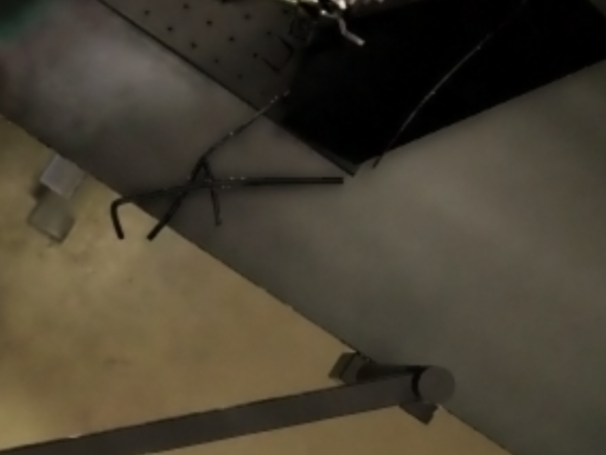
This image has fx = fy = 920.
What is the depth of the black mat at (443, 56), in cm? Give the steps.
True size: about 12.0 cm
Opposite edges: (420, 0), (470, 117)
Size in the image = sqrt((470 - 420)^2 + (117 - 0)^2) = 127 px
Depth = focal length * true size / size in the image = 920 * 12.0 / 127 = 86.9 cm
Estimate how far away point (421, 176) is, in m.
0.888
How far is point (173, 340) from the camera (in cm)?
179.4
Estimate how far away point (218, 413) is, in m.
0.636
